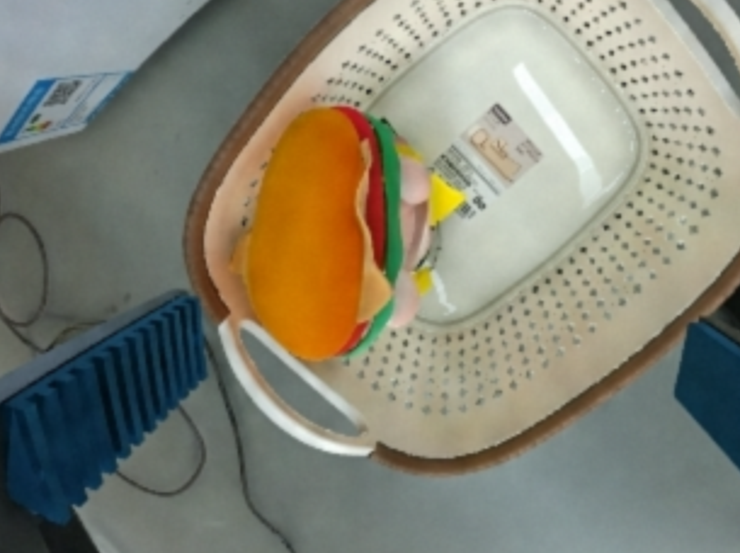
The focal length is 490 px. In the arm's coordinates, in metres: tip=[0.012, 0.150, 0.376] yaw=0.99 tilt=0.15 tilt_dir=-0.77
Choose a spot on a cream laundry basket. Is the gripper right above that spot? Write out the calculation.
Cream laundry basket: pixel (498, 105)
Where the gripper would land: (457, 148)
Error right in the picture ≈ 0.027 m
Error up in the picture ≈ 0.033 m
Picture right, in the arm's axes = (cos(yaw), sin(yaw)) = (cos(0.99), sin(0.99)) = (0.549, 0.836)
Picture up, in the arm's axes = (-sin(yaw), cos(yaw)) = (-0.836, 0.549)
Move = error right · picture right + error up · picture up = 0.027 · (0.549, 0.836) + 0.033 · (-0.836, 0.549) = (-0.013, 0.041) m
Target = tip + move = (0.012, 0.150) + (-0.013, 0.041) = (-0.001, 0.191) m
Distance to move = √((-0.013)² + 0.041²) = 0.043 m
Lined up (within 0.02 m)? 0.043 ≥ 0.02, so no
